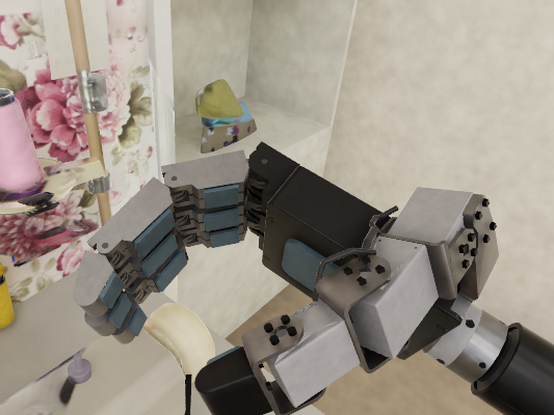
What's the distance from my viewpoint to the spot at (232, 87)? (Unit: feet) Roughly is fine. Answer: 6
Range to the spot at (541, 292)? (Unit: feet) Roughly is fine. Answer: 6
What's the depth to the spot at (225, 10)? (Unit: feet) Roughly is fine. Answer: 5
